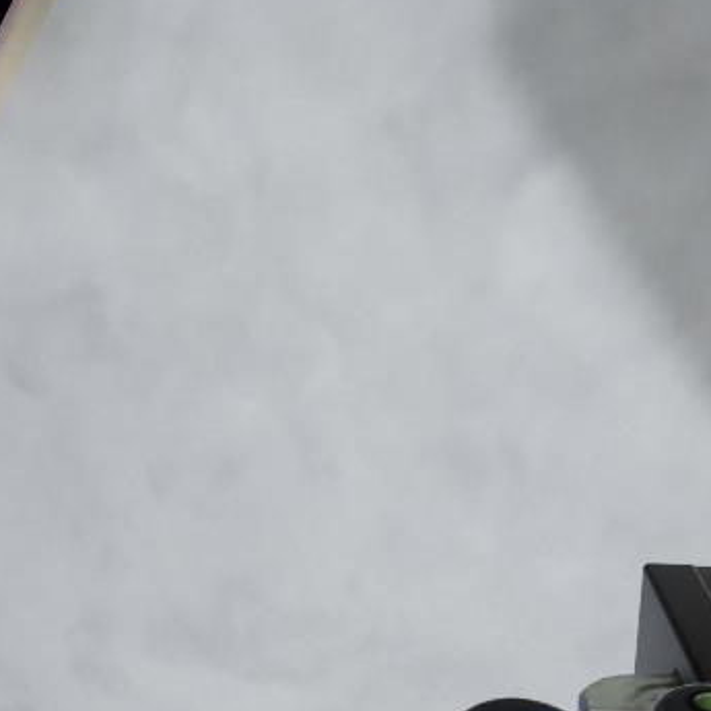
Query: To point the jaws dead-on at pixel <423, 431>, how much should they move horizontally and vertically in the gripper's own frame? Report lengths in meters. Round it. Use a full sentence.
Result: The sideways and vertical offset from the gripper's axis to pixel <423, 431> is 0.04 meters to the left and 0.05 meters down.
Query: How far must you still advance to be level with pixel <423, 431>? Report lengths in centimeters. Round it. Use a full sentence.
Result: Along where the gripper points, the separation between its tips and pixel <423, 431> is 26 centimeters.
